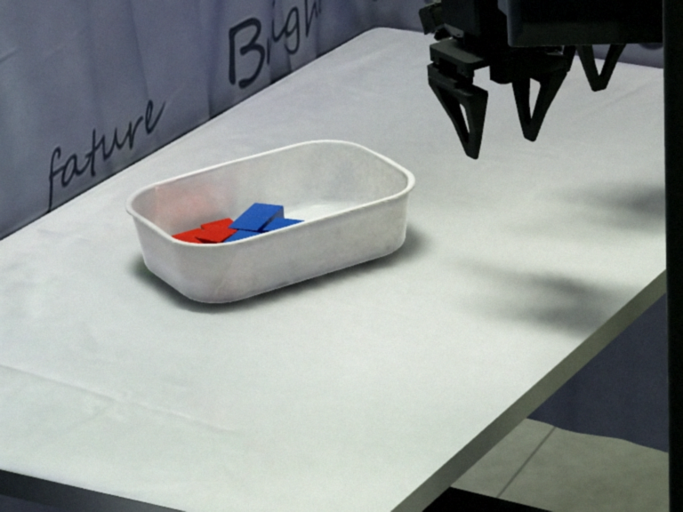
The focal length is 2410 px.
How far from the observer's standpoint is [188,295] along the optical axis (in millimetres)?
2245

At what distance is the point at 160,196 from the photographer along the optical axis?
7.692 ft

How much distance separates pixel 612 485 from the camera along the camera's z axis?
11.040 feet

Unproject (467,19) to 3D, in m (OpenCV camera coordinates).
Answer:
(0.108, -0.203, 2.069)

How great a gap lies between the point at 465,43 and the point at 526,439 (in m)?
1.483

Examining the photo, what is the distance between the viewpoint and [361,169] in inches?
94.42

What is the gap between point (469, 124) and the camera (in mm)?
2106

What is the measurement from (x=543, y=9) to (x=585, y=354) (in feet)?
1.557

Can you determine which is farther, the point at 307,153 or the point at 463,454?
the point at 307,153

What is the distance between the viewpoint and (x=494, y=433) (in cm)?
200.0

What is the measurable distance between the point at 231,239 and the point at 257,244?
0.240 feet

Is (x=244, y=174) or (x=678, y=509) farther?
(x=244, y=174)

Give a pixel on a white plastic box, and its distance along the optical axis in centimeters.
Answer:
[316,180], 242.6 centimeters

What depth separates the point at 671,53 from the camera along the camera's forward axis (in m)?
1.483

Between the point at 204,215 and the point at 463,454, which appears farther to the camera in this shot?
the point at 204,215

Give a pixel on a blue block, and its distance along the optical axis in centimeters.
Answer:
(259, 211), 234.3 centimeters

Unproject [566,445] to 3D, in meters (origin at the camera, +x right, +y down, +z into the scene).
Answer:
(0.325, 0.274, 3.479)

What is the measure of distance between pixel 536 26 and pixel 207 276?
0.573 metres

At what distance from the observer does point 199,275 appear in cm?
222.1
